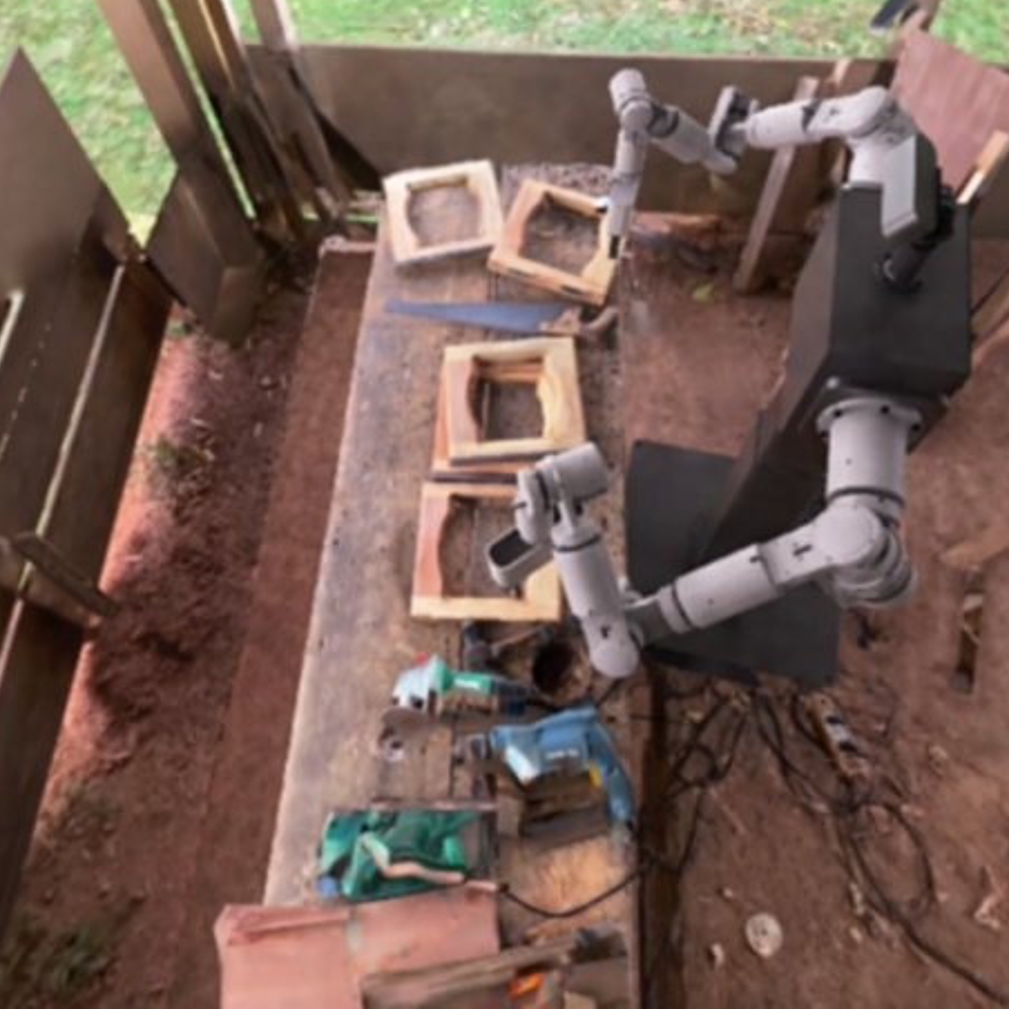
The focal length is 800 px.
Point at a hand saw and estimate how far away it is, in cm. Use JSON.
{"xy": [463, 313], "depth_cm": 188.8}
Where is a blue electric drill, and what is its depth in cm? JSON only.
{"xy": [552, 737], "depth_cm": 139.6}
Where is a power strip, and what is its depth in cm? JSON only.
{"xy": [844, 731], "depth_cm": 205.6}
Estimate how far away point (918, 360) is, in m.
1.044
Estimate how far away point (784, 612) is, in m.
1.976
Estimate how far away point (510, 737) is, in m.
1.406
